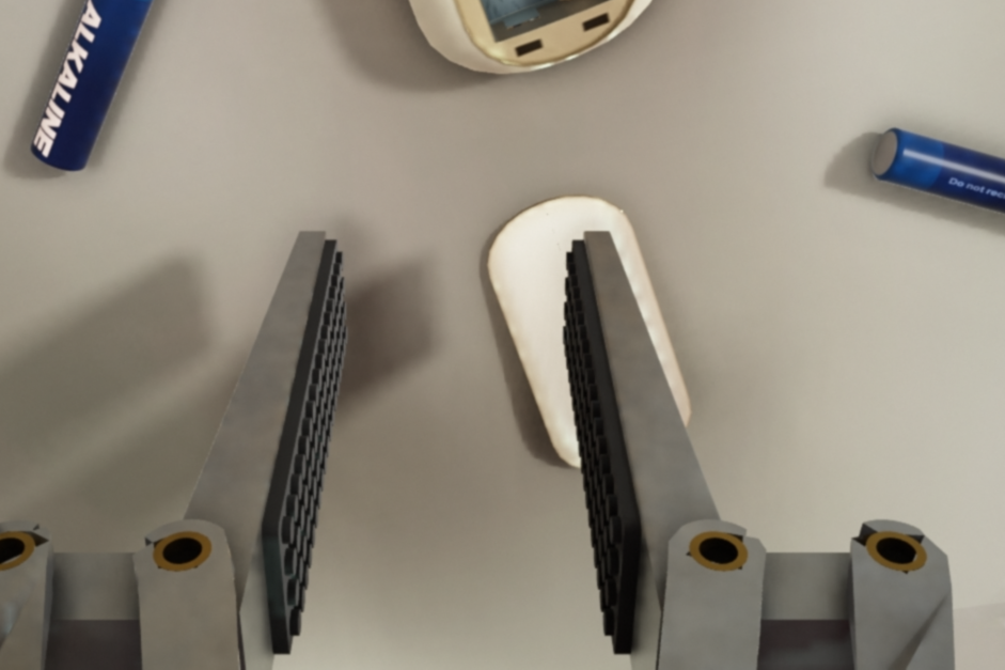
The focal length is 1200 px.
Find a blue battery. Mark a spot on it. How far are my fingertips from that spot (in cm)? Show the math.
Where the fingertips would meet: at (454, 291), depth ≈ 20.4 cm
Blue battery: at (89, 66), depth ≈ 20.5 cm
Ahead = object depth − fingertip depth = 20.5 − 20.4 = 0.1 cm
Right of the fingertips ≈ -6.2 cm
Down from the fingertips ≈ -3.8 cm
Straight-line distance = √(ahead² + right² + down²) = √(0.1² + (-6.2)² + (-3.8)²) = 7.3 cm
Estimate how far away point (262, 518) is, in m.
0.137
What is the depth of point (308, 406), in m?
0.159
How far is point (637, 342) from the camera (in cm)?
16.9
